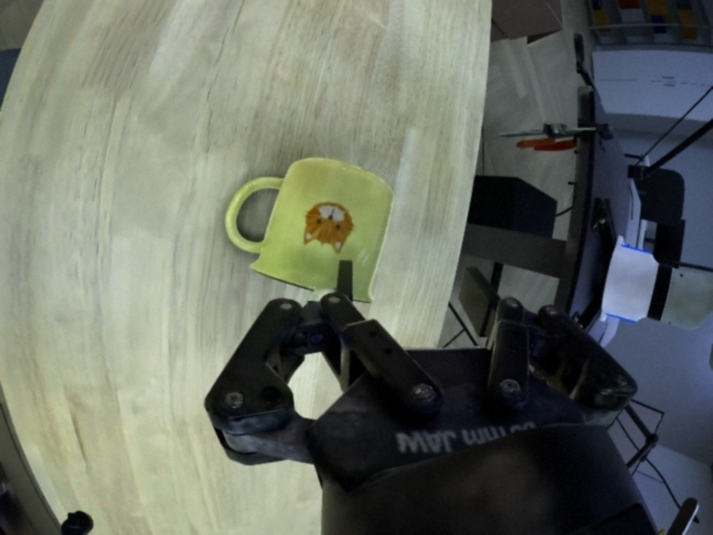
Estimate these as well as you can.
You're looking through the wrist camera. How would you move to aim straight at the mug? Answer in centimeters. Roughly is fine. Reply in plain English. To face the mug head-on, the hand should translate 6 centimeters left and 1 centimeter up.
Would you say the point at (x=333, y=138) is less than 9 centimeters from the gripper's fingertips? (Y/N) N.
Range to the mug? Answer in centimeters. Roughly is fine. Reply in plain English. From the viewpoint of this photo, the mug is 19 centimeters away.
